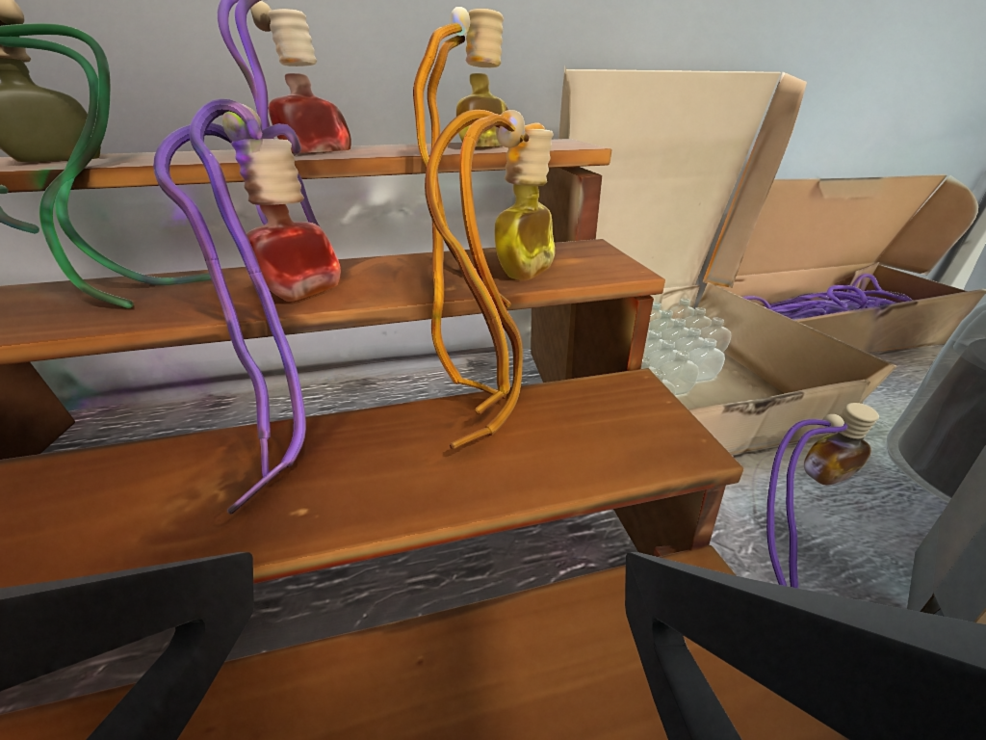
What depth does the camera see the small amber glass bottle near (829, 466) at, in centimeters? 27.5 centimetres
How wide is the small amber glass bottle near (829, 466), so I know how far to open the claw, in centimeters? 4.0 centimetres
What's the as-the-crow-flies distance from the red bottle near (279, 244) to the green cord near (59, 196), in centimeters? 10.4 centimetres
